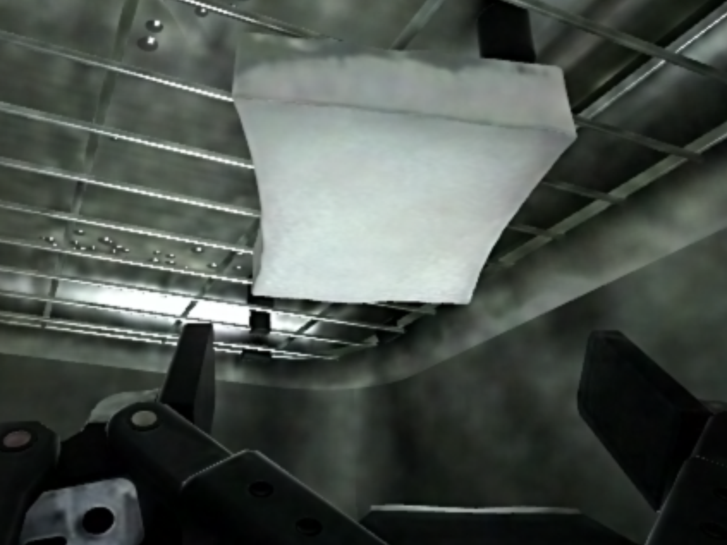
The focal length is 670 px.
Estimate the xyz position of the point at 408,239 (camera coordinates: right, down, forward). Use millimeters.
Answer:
(12, -9, 195)

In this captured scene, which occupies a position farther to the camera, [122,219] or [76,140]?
[122,219]

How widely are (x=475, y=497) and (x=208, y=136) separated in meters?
0.192

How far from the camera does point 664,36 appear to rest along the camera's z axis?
0.199 meters

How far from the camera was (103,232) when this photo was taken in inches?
11.43

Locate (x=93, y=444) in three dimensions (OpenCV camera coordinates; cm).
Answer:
(-4.4, 2.8, 10.8)

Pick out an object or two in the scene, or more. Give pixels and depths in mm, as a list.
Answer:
- white sponge (358, 183): 168 mm

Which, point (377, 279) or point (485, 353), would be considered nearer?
point (377, 279)

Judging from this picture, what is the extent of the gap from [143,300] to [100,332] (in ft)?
0.090

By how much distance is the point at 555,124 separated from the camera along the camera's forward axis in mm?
153

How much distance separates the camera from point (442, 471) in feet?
1.070

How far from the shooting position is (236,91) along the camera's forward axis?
0.445ft

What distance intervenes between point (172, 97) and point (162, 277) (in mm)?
142

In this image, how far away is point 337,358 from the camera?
371 millimetres

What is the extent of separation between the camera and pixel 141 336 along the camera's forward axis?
33.8 centimetres

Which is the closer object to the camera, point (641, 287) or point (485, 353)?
point (641, 287)

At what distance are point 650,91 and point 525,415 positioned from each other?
13.3 cm

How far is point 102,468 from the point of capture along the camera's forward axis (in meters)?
0.102
